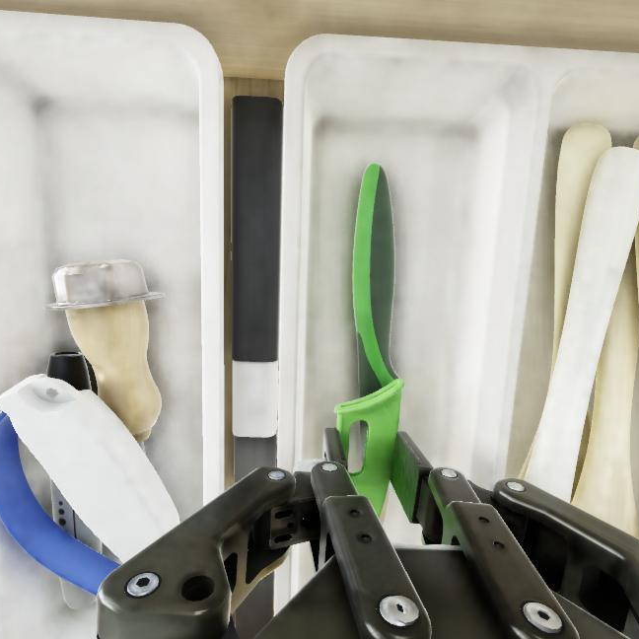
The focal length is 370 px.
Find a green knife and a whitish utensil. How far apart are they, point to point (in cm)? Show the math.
Green knife: pixel (373, 304), depth ≈ 17.3 cm
Whitish utensil: pixel (611, 212), depth ≈ 16.1 cm
Difference in the image plane ≈ 11.0 cm
Depth difference = 17.3 - 16.1 = 1.2 cm
Straight-line distance = √(difference in the image plane² + depth difference²) = √(11.0² + 1.2²) = 11.1 cm
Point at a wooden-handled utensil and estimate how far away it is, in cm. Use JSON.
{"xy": [120, 319], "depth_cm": 15.7}
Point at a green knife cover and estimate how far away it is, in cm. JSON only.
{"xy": [388, 410], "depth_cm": 15.8}
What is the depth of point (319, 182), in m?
0.179
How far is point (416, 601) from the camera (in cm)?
6.6
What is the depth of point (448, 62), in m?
0.135
